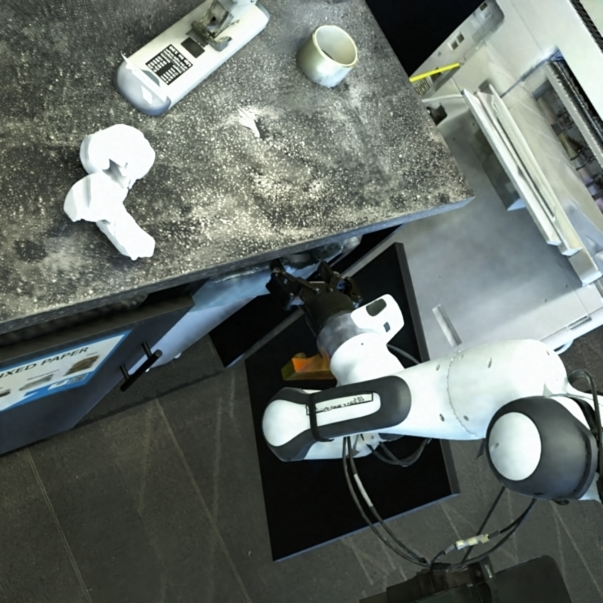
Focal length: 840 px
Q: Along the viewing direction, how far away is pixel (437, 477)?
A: Approx. 1.37 m.
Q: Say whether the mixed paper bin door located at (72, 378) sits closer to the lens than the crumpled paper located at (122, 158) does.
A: No.
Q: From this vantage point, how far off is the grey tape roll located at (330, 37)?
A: Approx. 1.32 m.
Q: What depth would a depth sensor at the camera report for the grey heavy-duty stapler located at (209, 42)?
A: Approx. 1.18 m.
